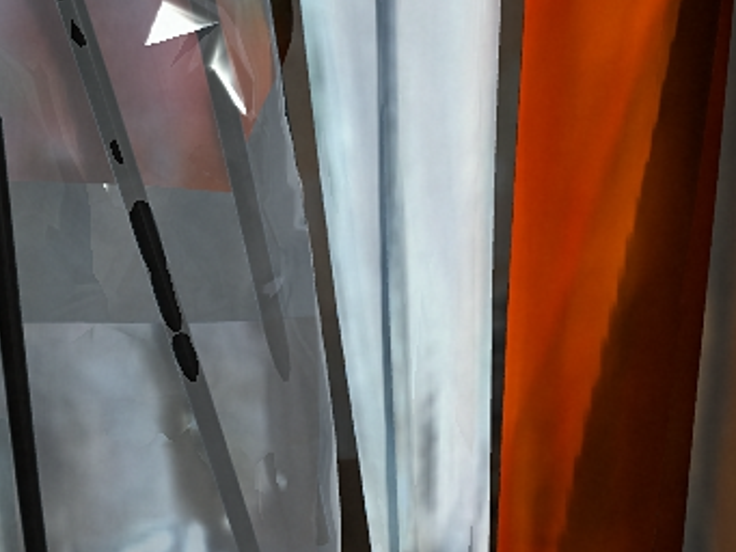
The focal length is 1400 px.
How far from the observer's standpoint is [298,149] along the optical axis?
25.8 cm

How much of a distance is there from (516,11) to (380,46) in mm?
98

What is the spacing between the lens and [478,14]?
0.167 m

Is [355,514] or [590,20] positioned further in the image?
[355,514]

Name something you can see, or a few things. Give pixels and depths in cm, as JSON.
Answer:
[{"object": "white narrow packet", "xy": [348, 139], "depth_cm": 17.7}]

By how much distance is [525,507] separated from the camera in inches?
7.89

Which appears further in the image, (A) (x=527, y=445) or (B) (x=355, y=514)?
(B) (x=355, y=514)

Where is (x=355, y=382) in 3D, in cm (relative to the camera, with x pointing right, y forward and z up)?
(-0.2, 19.6, -1.5)

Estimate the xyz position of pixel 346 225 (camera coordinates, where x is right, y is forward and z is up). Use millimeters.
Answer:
(-3, 183, 7)

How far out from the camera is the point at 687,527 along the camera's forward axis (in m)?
0.215

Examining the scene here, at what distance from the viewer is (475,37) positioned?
6.62 inches

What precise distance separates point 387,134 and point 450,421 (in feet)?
0.140

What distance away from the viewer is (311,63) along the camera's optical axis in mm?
174

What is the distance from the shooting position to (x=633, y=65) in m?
0.169

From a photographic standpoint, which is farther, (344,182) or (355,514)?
(355,514)

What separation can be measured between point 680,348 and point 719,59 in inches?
1.63

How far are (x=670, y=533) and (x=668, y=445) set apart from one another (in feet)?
0.053

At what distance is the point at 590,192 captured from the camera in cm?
17.7
